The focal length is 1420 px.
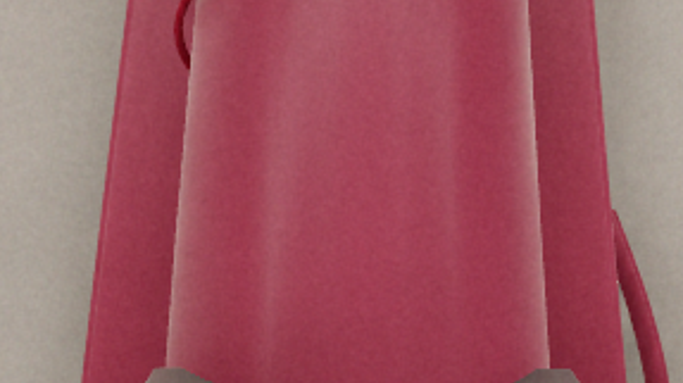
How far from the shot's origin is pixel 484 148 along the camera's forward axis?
0.324ft

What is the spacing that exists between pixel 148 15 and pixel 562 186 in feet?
0.136

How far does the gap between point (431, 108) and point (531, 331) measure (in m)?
0.017

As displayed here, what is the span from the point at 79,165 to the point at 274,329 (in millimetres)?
65

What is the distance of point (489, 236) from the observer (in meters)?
0.095

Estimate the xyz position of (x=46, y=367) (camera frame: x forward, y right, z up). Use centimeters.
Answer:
(13.9, -2.9, -1.7)

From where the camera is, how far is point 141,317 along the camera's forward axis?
0.117 metres

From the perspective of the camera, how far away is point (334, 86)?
0.098 m

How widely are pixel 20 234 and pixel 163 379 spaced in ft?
0.191

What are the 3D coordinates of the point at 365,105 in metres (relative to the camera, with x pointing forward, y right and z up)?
(0.097, 0.002, 0.006)

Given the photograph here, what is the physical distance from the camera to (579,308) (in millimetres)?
116

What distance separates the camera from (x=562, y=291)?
4.58 inches

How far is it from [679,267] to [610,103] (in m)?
0.020

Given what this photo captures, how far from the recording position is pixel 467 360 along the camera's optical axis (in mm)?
90

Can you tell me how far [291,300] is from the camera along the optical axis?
91 mm

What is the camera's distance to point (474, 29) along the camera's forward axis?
103mm

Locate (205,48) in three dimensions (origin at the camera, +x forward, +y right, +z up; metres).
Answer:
(0.108, -0.010, 0.011)

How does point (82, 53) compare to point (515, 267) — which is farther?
point (82, 53)

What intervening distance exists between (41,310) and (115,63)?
2.9 centimetres

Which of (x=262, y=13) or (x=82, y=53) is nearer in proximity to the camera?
(x=262, y=13)
